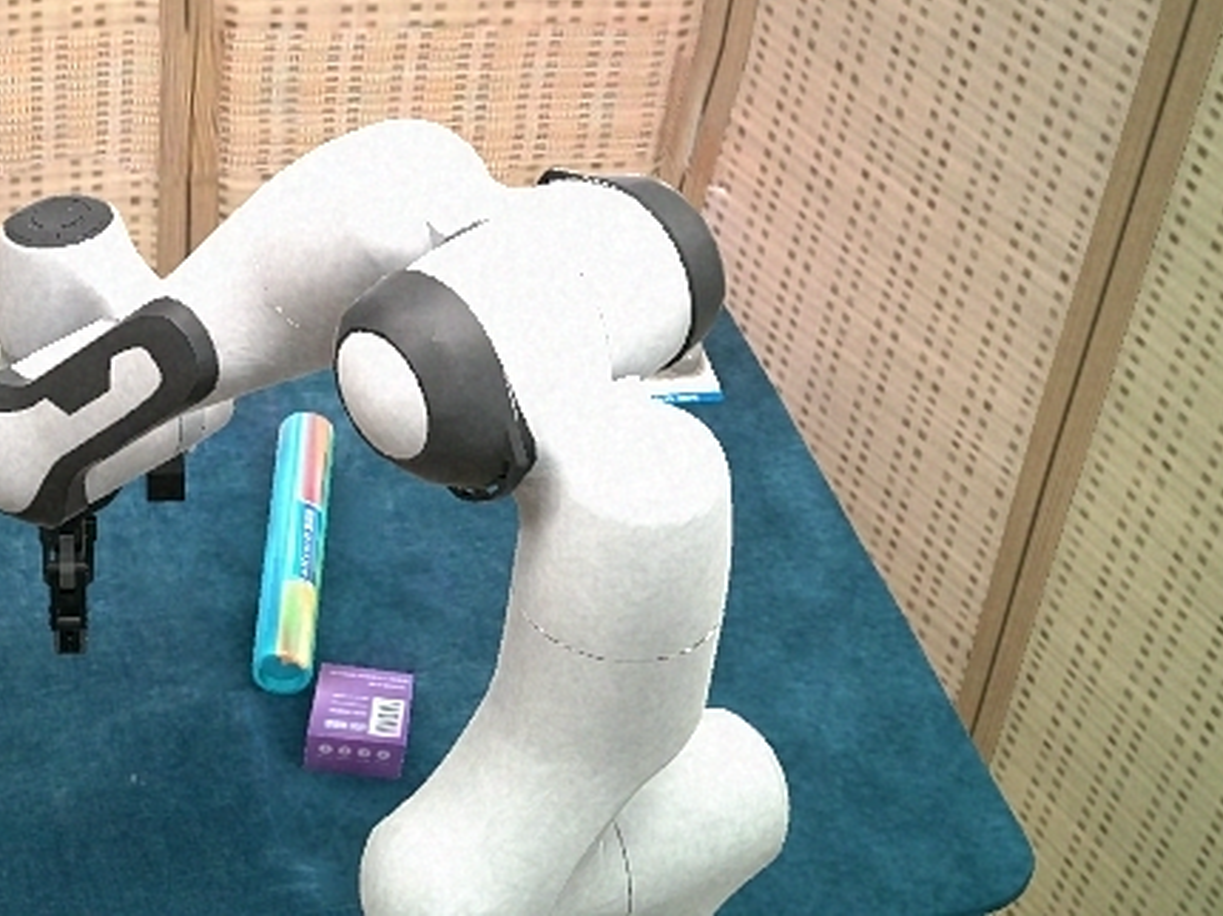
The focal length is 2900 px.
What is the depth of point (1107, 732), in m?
2.645
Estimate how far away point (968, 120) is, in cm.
254.5
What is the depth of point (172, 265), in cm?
287.1
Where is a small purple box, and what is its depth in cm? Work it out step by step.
Pixel: (348, 706)
Edge pixels: (352, 773), (365, 668)
Span in the image = √((365 − 352)² + (773 − 668)²) = 106 px
True span ≈ 7.9 cm
Depth = focal length × true span / span in the image = 2900 × 7.9 / 106 = 216.1 cm
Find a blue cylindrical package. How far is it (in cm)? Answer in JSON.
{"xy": [282, 647], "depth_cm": 212.6}
